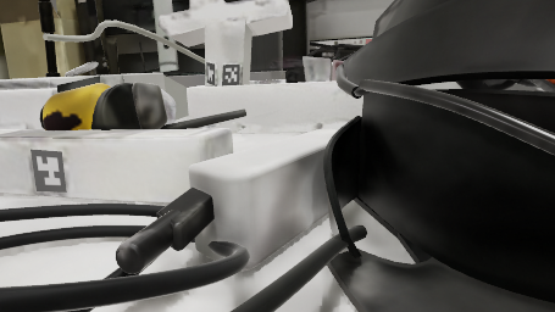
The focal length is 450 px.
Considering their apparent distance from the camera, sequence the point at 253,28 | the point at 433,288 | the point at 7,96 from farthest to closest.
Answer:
the point at 253,28
the point at 7,96
the point at 433,288

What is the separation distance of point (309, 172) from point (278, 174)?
0.82 inches

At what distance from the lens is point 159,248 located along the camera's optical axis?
103 mm

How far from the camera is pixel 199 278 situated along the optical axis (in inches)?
3.30

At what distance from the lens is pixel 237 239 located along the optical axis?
4.78 inches

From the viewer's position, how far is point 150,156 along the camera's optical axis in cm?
19.5

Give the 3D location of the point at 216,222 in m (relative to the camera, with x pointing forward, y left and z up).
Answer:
(0.126, 0.017, -0.018)

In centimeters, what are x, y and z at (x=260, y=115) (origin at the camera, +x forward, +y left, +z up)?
(41.1, 1.5, 3.7)

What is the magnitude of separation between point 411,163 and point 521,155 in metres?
0.041

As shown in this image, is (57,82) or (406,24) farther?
(57,82)

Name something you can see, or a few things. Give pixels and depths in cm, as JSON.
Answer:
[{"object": "white charger", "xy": [250, 199], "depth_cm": 12.1}]

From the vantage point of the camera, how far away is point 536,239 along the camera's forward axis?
82mm

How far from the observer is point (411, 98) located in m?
0.101

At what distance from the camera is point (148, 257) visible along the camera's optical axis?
9.9 centimetres

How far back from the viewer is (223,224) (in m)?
0.123

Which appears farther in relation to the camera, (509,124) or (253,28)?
(253,28)

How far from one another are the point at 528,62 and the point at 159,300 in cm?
9.8
